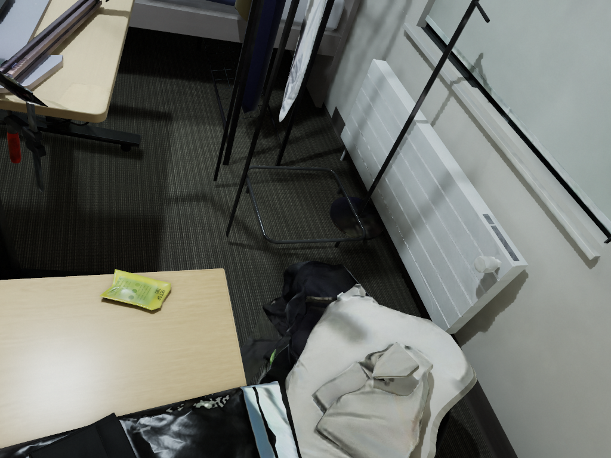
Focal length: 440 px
Query: For the log: distance between the point at (574, 85) and the point at (449, 158) (m)? Just the number.
Result: 0.47
Query: What's the depth to the white cloth at (386, 381) (m)? Just the number.
Result: 1.15
Query: From the camera's viewpoint, is the yellow green packet at (154, 297) closer in than the point at (319, 4)? Reply YES or NO.
Result: YES
Query: Distance between the white cloth at (386, 381) and the yellow green packet at (154, 297) please
Use m. Just the number.
Result: 0.68
